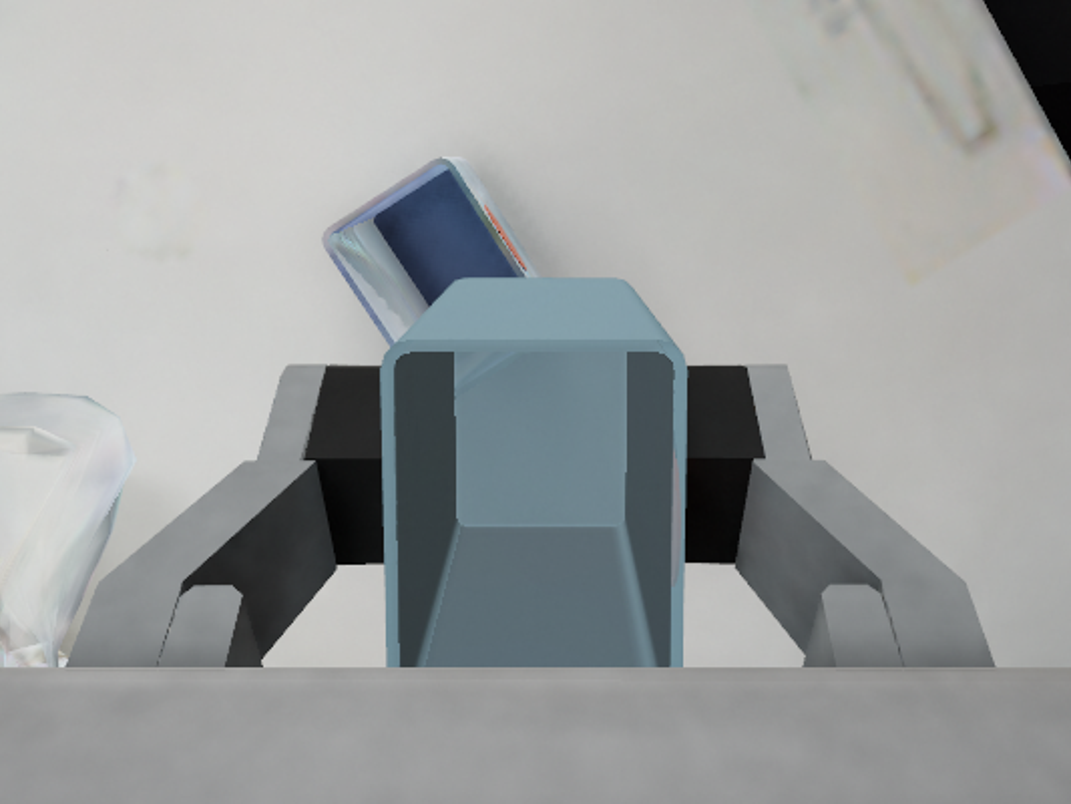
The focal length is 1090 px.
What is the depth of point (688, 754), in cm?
8.0
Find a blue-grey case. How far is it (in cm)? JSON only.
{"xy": [541, 384], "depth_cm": 17.5}
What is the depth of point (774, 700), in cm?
8.4
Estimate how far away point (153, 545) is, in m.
0.105
